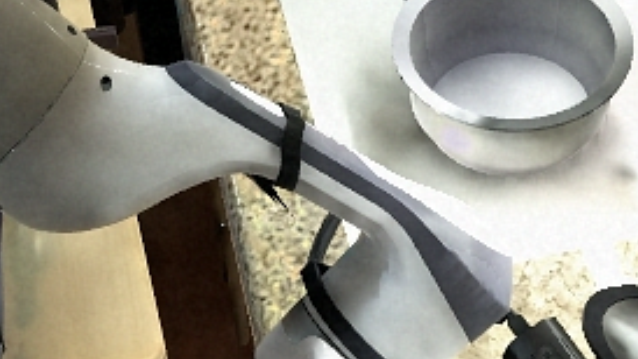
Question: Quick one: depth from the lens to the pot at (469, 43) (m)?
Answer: 1.88 m

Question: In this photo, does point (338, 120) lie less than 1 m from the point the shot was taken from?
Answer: no

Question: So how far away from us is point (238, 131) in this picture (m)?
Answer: 1.05 m

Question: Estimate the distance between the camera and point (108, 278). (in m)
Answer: 1.64 m

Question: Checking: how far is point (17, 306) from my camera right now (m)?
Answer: 1.63 m

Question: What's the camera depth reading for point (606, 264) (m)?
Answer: 1.52 m

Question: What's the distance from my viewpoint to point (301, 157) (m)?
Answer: 1.06 m

